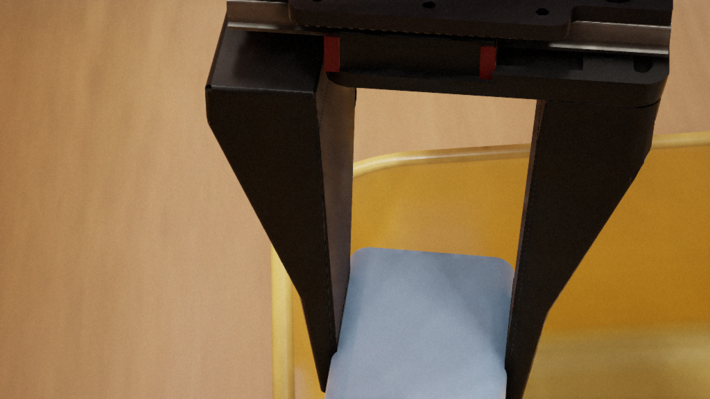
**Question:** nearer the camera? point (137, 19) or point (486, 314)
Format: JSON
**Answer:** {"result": "point (486, 314)"}

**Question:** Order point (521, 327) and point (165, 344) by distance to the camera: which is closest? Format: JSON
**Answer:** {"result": "point (521, 327)"}

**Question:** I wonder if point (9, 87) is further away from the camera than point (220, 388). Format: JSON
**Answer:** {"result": true}

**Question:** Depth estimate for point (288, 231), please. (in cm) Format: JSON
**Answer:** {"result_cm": 39.8}

